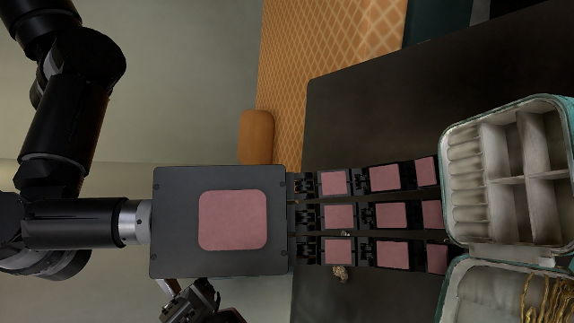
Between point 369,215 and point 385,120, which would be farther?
point 385,120

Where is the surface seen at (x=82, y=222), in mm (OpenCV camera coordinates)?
(-190, 57, 304)

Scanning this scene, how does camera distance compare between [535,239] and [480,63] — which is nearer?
[535,239]

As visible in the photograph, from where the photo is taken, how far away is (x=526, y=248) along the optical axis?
193 mm

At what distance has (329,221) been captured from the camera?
0.329 metres

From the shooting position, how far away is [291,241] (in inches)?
12.72

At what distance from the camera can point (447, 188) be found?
10.12 inches

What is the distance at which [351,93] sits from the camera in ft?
1.787

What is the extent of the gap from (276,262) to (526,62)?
0.279 meters

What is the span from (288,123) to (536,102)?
5.213ft

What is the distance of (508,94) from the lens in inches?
11.29

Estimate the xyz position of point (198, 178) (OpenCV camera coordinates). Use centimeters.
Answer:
(-8.7, 1.6, 32.1)

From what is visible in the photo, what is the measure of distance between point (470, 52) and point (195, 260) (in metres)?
0.337

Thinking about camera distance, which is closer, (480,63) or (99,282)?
(480,63)

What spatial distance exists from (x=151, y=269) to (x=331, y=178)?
19.4 centimetres

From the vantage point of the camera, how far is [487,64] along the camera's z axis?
307 mm

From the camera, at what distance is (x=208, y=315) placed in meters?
0.226

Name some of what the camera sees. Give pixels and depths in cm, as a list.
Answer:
- gold necklace [555,317]: 17.8 cm
